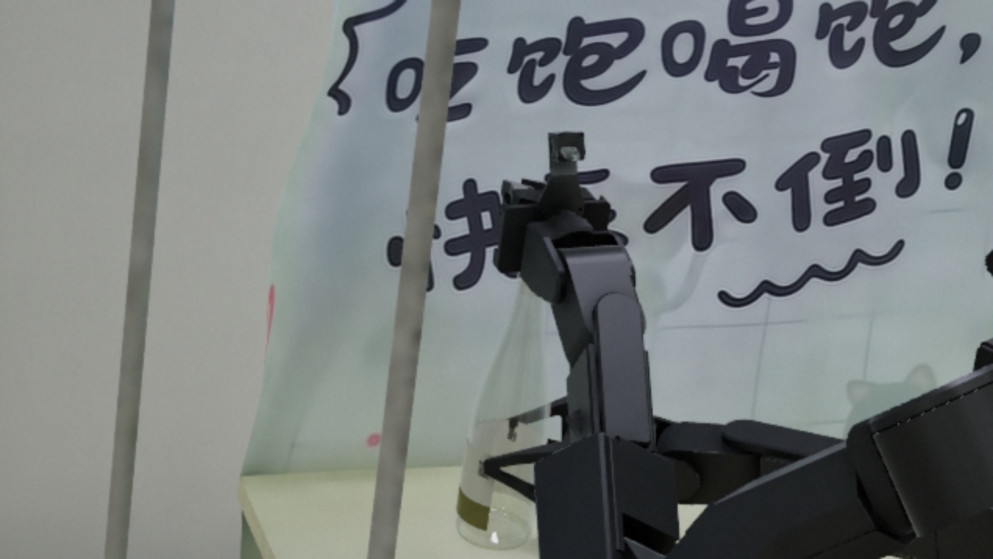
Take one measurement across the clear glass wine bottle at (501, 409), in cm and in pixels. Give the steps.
Physical size: about 7.2 cm
Edges: (473, 405), (549, 418)
Apparent size = sqrt((549 - 473)^2 + (418 - 405)^2) = 77 px
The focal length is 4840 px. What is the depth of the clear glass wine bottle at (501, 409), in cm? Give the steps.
Depth = focal length * physical size / apparent size = 4840 * 7.2 / 77 = 452.6 cm
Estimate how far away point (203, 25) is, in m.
5.382
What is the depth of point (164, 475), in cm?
566.2
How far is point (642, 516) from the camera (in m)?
4.084
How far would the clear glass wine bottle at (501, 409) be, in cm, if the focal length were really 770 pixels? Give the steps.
Depth = focal length * physical size / apparent size = 770 * 7.2 / 77 = 72.0 cm
